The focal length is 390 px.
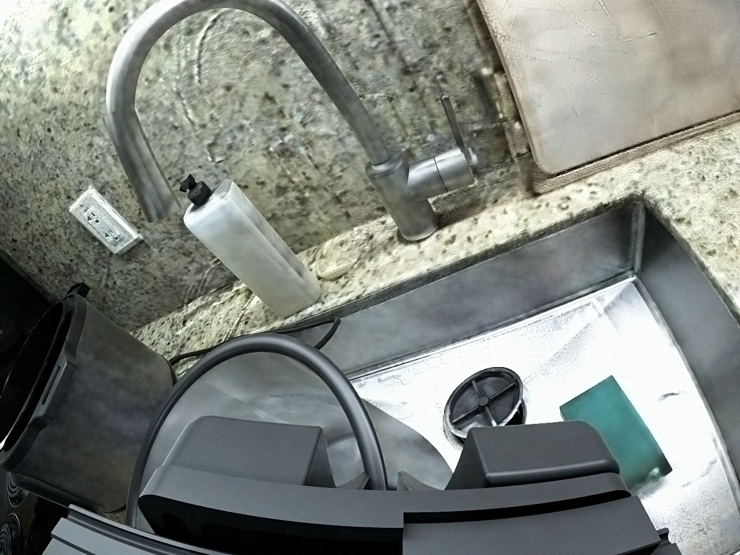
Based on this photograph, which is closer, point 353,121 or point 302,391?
point 302,391

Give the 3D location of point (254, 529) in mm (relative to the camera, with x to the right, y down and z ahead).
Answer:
(-12, 27, 34)

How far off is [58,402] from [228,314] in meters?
0.30

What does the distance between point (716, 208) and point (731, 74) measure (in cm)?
22.1

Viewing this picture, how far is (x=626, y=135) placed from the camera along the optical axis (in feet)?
1.20

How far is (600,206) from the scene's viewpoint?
36.0 cm

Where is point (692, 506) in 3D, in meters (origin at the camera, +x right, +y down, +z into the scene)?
(0.329, 0.234, 0.244)

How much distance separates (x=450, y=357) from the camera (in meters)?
0.51

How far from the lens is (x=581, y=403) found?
358 millimetres

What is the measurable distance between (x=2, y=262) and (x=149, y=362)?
425 millimetres

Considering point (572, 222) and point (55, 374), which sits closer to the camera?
point (55, 374)

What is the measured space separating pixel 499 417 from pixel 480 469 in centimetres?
41.9

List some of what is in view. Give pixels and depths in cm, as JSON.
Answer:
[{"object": "dark gray sink stopper", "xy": [489, 390], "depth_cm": 44.0}, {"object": "white soap bottle", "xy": [262, 273], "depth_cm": 41.7}, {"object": "faucet", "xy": [412, 193], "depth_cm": 40.5}]

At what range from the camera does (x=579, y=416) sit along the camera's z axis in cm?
35.2

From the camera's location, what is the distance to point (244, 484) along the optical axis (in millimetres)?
37

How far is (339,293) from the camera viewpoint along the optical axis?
455 millimetres

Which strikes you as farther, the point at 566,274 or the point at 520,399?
the point at 566,274

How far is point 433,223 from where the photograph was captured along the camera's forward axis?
0.45 metres
